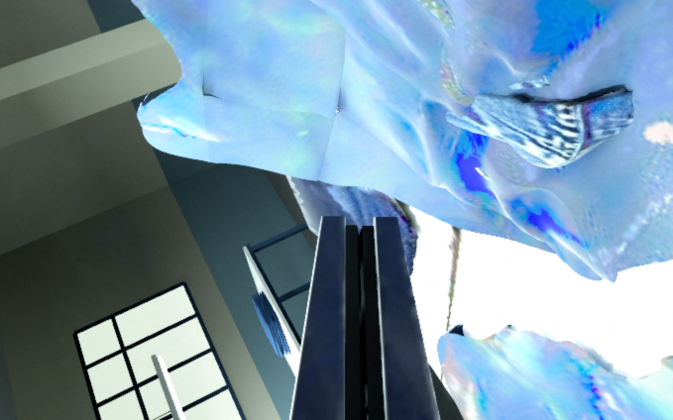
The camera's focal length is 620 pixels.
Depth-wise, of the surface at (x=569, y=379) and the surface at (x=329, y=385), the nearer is the surface at (x=329, y=385).
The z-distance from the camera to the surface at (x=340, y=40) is 525 millimeters.
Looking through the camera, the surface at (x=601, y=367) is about 677 millimeters away.
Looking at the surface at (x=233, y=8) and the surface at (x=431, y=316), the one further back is the surface at (x=431, y=316).
